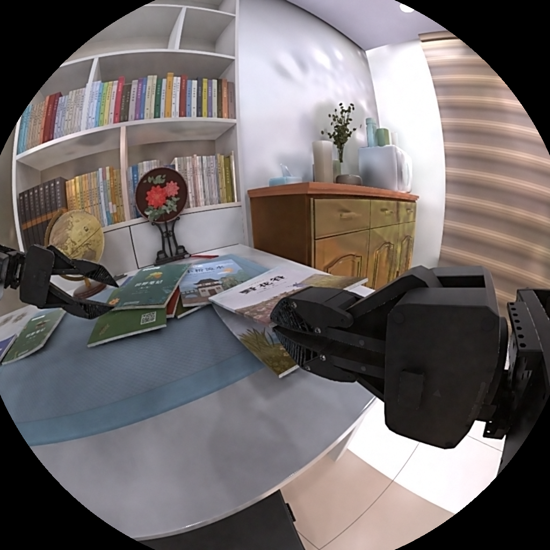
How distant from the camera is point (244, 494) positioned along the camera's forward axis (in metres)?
0.097

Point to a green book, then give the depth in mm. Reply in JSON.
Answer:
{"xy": [48, 320], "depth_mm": 287}

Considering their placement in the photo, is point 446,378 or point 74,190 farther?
point 74,190

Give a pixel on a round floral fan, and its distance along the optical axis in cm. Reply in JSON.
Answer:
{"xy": [156, 195], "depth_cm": 62.8}

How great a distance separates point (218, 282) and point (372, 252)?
0.757 meters

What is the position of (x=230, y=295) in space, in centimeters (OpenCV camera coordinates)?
(-7.4, 3.4, 33.7)

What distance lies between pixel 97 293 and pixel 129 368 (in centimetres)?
43.4

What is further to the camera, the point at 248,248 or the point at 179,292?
the point at 248,248

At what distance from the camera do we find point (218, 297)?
34.8cm

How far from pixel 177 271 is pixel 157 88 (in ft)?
2.532

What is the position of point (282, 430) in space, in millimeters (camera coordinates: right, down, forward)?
(7, 149, 159)

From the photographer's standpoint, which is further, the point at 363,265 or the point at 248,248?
the point at 363,265

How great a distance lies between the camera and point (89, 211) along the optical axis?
533 millimetres

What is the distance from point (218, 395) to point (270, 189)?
70.2 cm

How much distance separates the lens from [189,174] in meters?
0.736

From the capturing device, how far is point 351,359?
11.1cm

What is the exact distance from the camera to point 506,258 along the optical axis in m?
0.811

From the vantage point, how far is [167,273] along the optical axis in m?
0.454

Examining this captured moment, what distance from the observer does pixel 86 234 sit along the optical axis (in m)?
0.403
